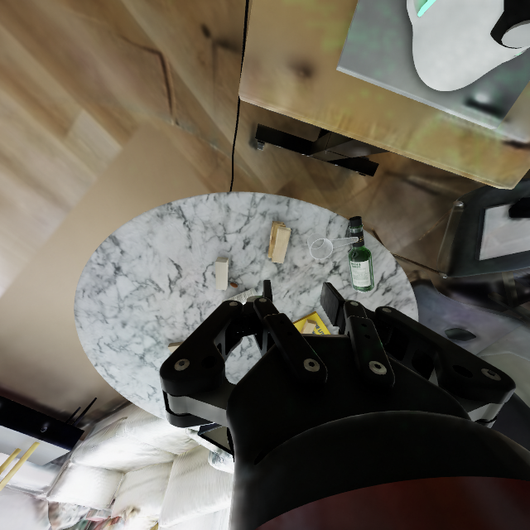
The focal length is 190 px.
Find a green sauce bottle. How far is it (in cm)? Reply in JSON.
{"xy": [359, 275], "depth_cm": 41.3}
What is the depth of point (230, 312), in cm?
10.6
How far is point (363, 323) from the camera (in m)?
0.096
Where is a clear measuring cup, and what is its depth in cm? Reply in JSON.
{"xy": [317, 248], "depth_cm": 43.0}
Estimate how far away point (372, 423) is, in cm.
3.5
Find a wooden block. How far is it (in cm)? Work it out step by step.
Position in the image: (277, 251)
Edges: (277, 262), (285, 226)
Size in the image = sqrt((285 - 277)^2 + (262 - 226)^2) = 37 px
Actual size: about 7.7 cm
Depth = focal length * actual size / size in the image = 190 * 7.7 / 37 = 39.5 cm
